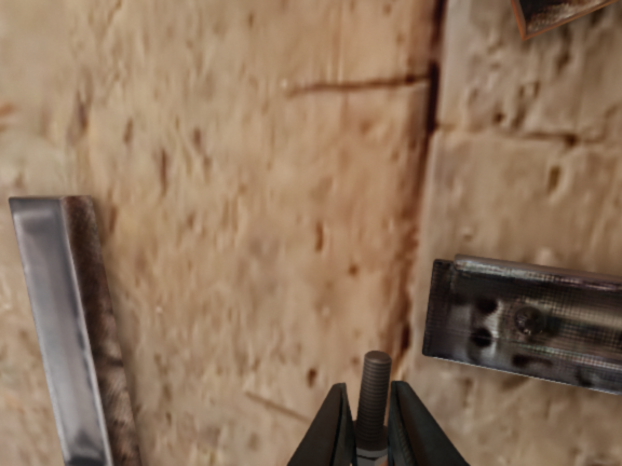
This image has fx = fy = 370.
the metal square ruler at pixel (80, 408) distance from fingertips: 5 inches.
